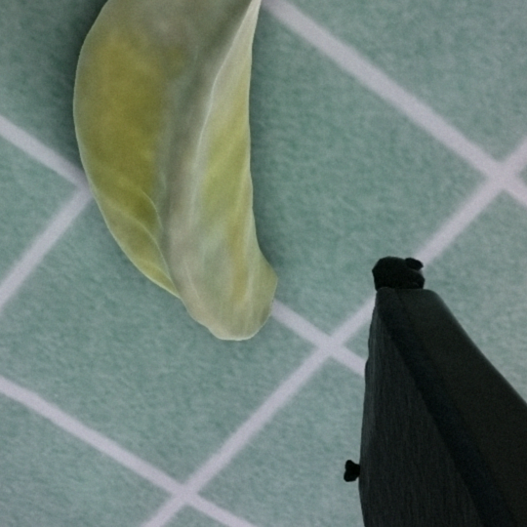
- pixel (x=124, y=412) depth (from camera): 20 centimetres.
